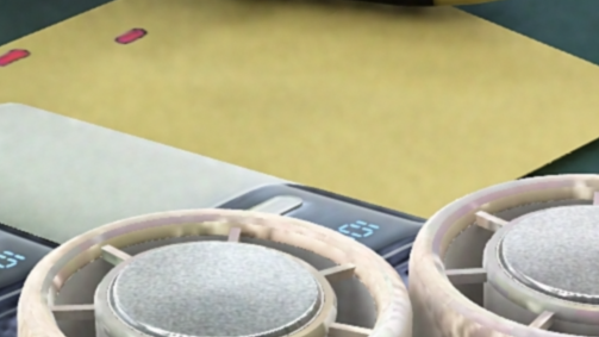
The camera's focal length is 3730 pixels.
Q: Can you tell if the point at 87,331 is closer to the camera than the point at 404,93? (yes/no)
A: Yes
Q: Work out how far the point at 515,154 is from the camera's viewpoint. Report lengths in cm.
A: 67.7
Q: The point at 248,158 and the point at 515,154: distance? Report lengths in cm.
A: 4.9
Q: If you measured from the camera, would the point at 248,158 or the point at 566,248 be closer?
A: point at 566,248
